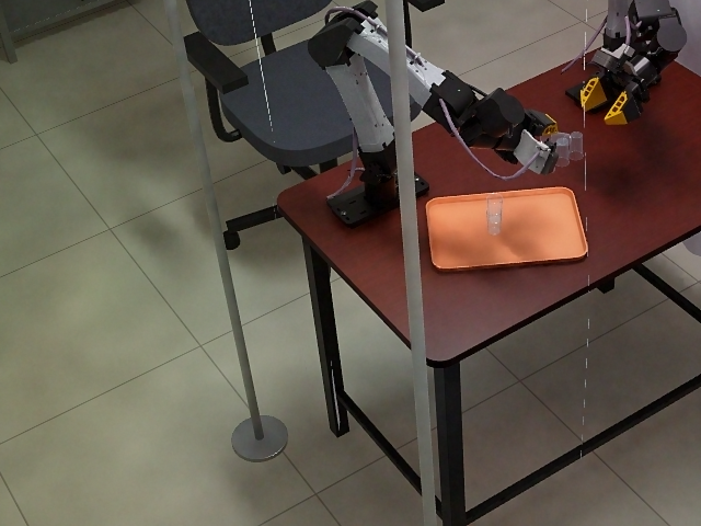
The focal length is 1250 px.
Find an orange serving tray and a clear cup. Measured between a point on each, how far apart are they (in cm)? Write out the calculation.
Orange serving tray: pixel (457, 229), depth ≈ 246.2 cm
Clear cup: pixel (492, 212), depth ≈ 243.3 cm
Offset in the image plane ≈ 7.4 cm
Depth offset = 246.2 - 243.3 = 2.9 cm
Straight-line distance = √(offset in the image plane² + depth offset²) = √(7.4² + 2.9²) = 7.9 cm
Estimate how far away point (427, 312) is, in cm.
230.1
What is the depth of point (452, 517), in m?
2.59
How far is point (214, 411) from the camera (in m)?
3.16
